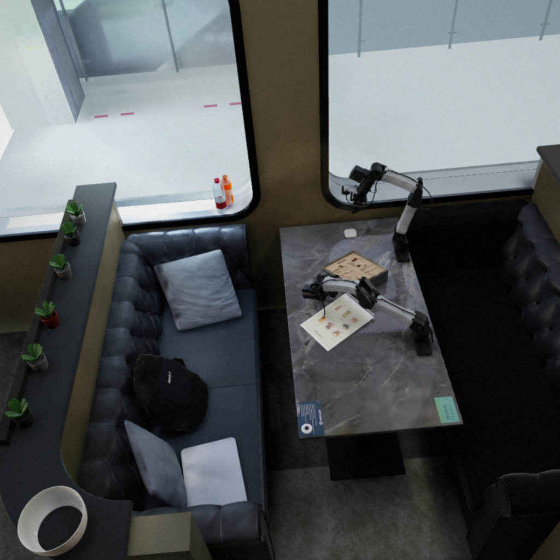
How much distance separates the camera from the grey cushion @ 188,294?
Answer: ~10.5 feet.
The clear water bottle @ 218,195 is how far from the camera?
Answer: ~10.4 feet.
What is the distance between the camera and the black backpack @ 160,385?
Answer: ~8.8 feet.
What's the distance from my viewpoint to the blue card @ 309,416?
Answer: ~8.2 feet.
